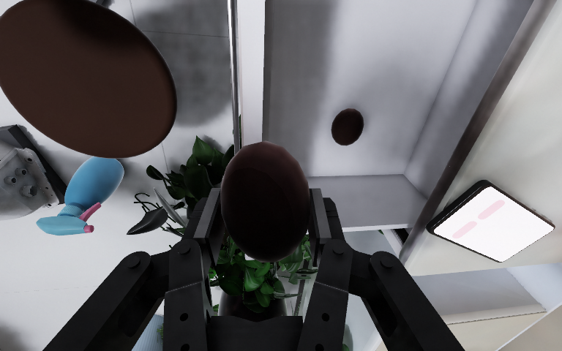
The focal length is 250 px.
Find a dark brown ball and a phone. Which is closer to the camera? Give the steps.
Dark brown ball: at (251, 219), depth ≈ 11.5 cm
Phone: at (480, 227), depth ≈ 28.2 cm
Compare the depths: 11.5 < 28.2
Answer: dark brown ball
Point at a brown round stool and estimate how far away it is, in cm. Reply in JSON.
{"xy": [84, 70], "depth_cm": 33.1}
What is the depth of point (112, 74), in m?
0.338
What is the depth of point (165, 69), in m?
0.348
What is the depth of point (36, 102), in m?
0.345
